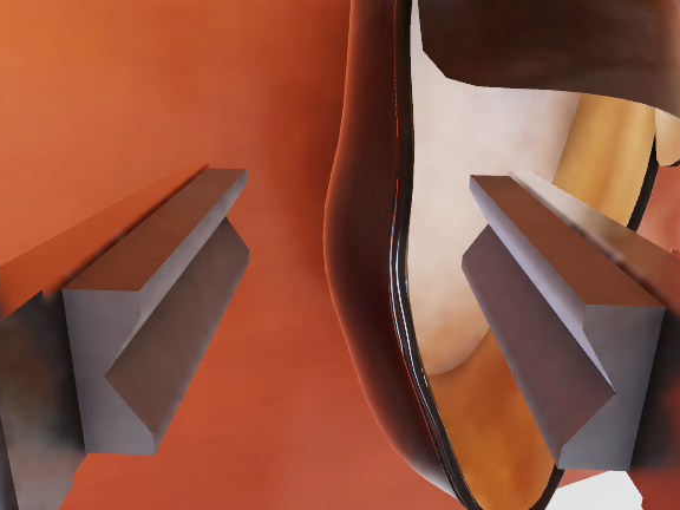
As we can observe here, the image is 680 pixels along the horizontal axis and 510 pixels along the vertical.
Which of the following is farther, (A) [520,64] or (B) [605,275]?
(A) [520,64]

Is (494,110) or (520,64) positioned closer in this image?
(520,64)

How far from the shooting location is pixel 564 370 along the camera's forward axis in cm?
6.9

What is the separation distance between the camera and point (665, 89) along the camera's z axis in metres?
0.102

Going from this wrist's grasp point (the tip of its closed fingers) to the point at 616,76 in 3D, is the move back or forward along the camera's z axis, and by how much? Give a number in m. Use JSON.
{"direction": "back", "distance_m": 0.022}

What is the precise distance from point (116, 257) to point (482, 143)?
0.423 ft

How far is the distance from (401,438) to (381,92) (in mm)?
87

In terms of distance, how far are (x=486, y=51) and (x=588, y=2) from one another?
1.8 cm

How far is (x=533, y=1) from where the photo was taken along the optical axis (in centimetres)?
9.9

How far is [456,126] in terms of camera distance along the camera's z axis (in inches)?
6.61

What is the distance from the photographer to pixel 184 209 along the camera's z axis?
3.39 inches

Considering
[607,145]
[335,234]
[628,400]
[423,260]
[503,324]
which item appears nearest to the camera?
[628,400]

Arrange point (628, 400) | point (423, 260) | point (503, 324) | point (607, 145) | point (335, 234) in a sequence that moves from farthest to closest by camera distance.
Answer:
1. point (423, 260)
2. point (607, 145)
3. point (335, 234)
4. point (503, 324)
5. point (628, 400)

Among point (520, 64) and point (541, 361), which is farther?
point (520, 64)

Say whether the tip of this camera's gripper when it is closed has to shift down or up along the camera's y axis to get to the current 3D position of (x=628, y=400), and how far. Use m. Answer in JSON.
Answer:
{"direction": "down", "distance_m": 0.023}

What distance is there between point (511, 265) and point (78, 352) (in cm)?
6.7

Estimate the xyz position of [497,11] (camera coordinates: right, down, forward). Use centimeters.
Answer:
(2.7, -4.1, 10.0)

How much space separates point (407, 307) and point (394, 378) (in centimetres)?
2.4

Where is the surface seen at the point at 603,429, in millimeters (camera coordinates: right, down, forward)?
(27, 18, 61)

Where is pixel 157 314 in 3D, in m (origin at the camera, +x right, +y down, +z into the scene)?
(-0.023, 0.008, 0.076)

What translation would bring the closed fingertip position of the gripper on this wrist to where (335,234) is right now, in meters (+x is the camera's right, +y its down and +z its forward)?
(-0.004, 0.003, 0.021)

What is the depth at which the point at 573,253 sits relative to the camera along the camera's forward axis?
0.071 metres

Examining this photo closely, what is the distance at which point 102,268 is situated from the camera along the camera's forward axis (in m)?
0.063

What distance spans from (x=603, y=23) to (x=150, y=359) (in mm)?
88

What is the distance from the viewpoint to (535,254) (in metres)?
0.073

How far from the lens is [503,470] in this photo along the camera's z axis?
0.162 metres

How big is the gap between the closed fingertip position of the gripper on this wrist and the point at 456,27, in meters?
0.040
